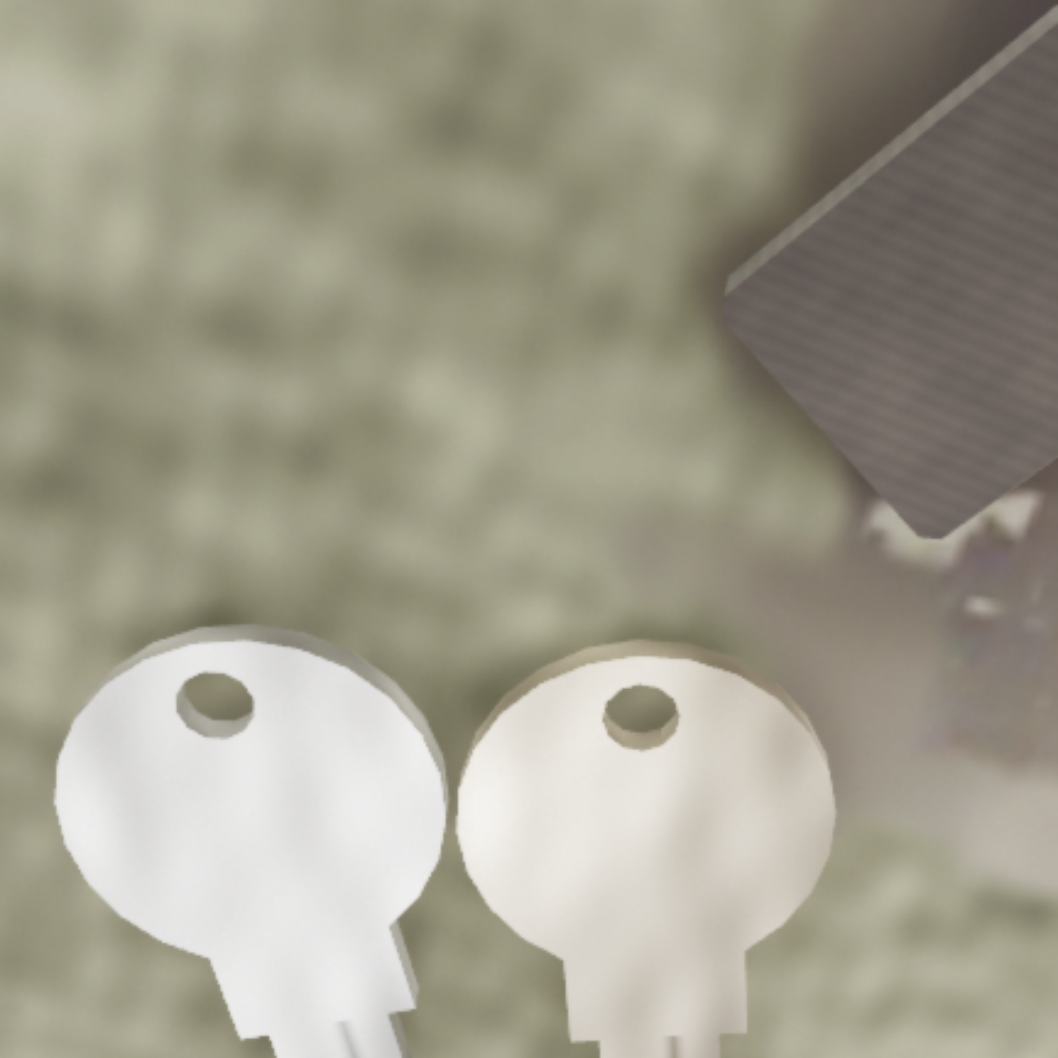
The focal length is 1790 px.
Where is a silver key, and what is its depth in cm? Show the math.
Position in the image: (209, 816)
Edges: (56, 809), (435, 865)
Span in the image = √((435 − 56)² + (865 − 809)²) = 383 px
Physical span ≈ 2.5 cm
Depth = focal length × physical span / span in the image = 1790 × 2.5 / 383 = 11.7 cm
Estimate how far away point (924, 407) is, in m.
0.10
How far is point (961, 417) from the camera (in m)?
0.10
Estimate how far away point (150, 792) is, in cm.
11.5
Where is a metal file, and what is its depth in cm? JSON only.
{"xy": [1012, 300], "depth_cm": 10.1}
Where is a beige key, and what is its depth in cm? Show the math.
Position in the image: (664, 929)
Edges: (465, 762), (790, 915)
Span in the image = √((790 − 465)² + (915 − 762)²) = 359 px
Physical span ≈ 2.5 cm
Depth = focal length × physical span / span in the image = 1790 × 2.5 / 359 = 12.5 cm
